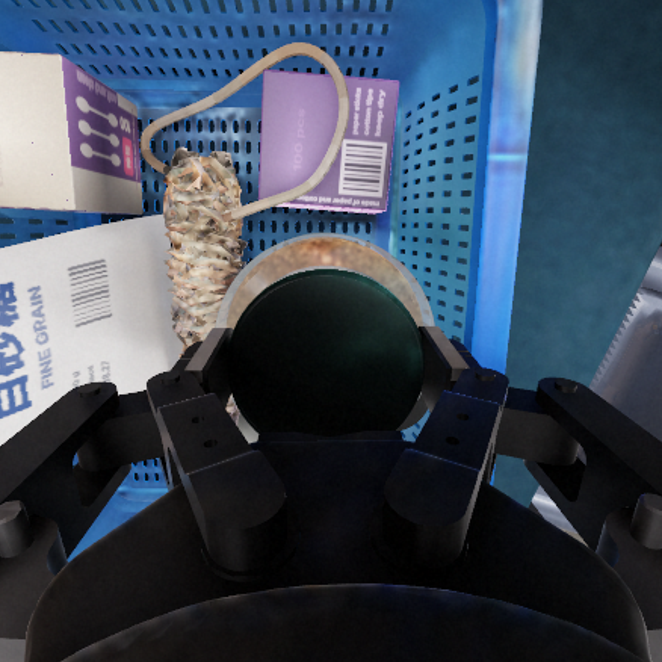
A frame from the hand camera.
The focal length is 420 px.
Query: Tell me whether the purple box at <304, 123> is closer to the camera than the spot at pixel <313, 283>. Reply YES or NO.
Result: NO
Query: Depth of the spot at pixel <380, 145> from the viewer? No need to be exact.
Result: 21 centimeters
Query: Does the camera see the spot at pixel <487, 549> from a shorter distance than the spot at pixel <389, 248>? Reply YES or NO.
Result: YES
Query: Which one is more distant from the lens: the spot at pixel <201, 15> or the spot at pixel <111, 352>?
Result: the spot at pixel <111, 352>
Query: depth from camera for the spot at pixel <408, 578>
No need to be exact.
Result: 6 centimeters
Query: In the actual world, the spot at pixel <313, 283> is how far from the purple box at <304, 123>? No need to be exact.
Result: 12 centimeters
